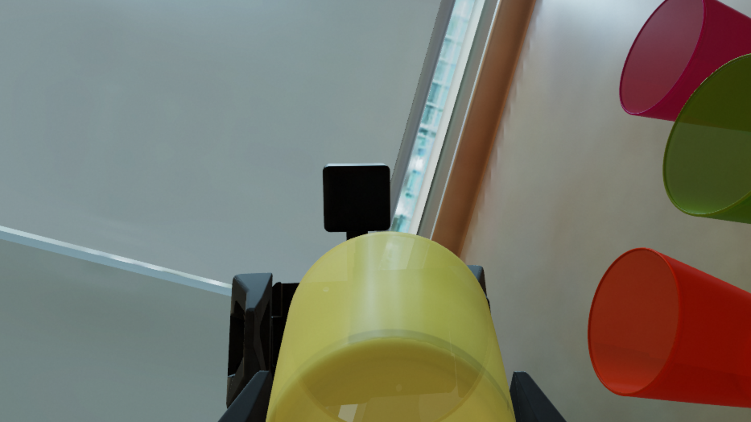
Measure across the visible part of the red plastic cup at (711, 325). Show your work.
True size: about 6.3 cm
Edges: (678, 401), (730, 284)
Apparent size = sqrt((730 - 678)^2 + (401 - 284)^2) = 128 px
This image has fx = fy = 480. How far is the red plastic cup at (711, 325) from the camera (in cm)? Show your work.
Depth = focal length * true size / apparent size = 480 * 6.3 / 128 = 23.6 cm
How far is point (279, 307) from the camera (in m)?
0.271
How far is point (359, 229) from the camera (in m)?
0.302
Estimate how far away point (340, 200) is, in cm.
29.8
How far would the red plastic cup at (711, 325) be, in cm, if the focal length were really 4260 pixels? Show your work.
Depth = focal length * true size / apparent size = 4260 * 6.3 / 128 = 209.7 cm
